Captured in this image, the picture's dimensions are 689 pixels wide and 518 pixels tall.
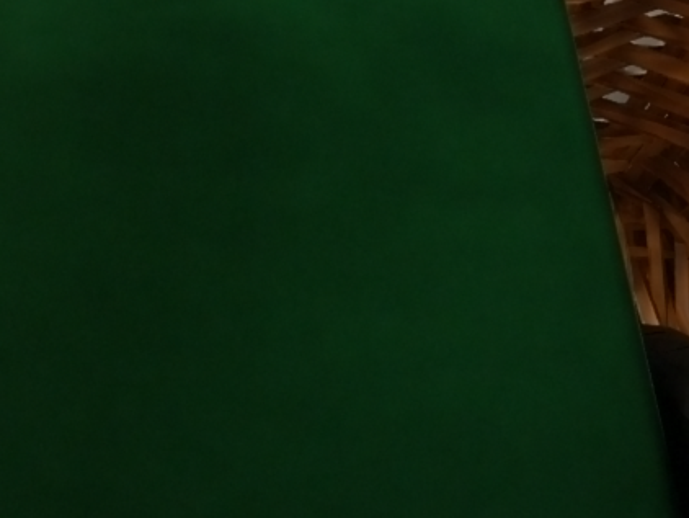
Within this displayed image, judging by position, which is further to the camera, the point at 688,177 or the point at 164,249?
the point at 688,177

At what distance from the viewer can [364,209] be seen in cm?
7.3

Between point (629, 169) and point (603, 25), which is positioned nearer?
point (603, 25)

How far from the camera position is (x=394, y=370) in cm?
7.1

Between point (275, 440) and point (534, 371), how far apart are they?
0.017 meters

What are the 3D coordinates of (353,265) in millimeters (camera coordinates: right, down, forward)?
(1, 0, 72)

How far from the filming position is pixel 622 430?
2.79 inches

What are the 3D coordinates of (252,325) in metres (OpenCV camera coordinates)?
(-0.006, 0.004, 0.071)

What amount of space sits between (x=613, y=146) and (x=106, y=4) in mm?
122

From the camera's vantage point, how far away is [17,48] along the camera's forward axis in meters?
0.074

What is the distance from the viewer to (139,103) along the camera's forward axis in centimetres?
7.4

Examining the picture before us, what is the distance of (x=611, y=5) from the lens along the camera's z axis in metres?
0.166

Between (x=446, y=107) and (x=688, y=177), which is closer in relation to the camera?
(x=446, y=107)

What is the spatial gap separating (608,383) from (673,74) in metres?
0.109

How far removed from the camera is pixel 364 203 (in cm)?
7.3

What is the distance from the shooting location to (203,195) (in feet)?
0.239
